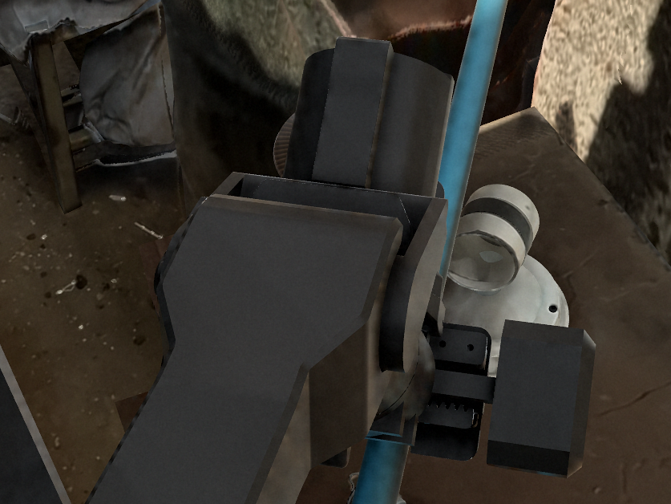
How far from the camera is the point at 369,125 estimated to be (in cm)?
41.5

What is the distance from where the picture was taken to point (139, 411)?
30.5 cm

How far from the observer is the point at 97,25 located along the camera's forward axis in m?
1.73

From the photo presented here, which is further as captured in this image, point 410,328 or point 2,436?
point 2,436

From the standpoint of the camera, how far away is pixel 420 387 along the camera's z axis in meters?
0.48

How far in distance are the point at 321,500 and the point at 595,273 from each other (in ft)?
0.84

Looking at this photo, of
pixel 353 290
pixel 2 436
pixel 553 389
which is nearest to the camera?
pixel 353 290

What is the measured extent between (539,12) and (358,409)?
0.97 m

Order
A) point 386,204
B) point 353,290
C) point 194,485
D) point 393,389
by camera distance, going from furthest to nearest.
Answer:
point 393,389 → point 386,204 → point 353,290 → point 194,485

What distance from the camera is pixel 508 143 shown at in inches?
37.15

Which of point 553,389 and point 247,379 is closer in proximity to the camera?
point 247,379

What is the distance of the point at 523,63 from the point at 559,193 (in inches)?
16.99

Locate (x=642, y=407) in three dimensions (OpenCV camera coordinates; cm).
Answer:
(19.5, 9.9, 77.6)

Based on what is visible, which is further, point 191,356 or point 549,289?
point 549,289

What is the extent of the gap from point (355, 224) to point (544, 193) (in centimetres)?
57.2

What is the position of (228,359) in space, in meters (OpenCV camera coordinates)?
(-0.028, 0.028, 0.318)

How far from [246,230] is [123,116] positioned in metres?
1.54

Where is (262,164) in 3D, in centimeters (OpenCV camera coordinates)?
(-8.7, -10.3, 144.1)

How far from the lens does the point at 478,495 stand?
0.74 meters

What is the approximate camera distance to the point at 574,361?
1.652 ft

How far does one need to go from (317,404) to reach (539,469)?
205 millimetres

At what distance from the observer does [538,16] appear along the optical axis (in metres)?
1.25

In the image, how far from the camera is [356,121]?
0.42m
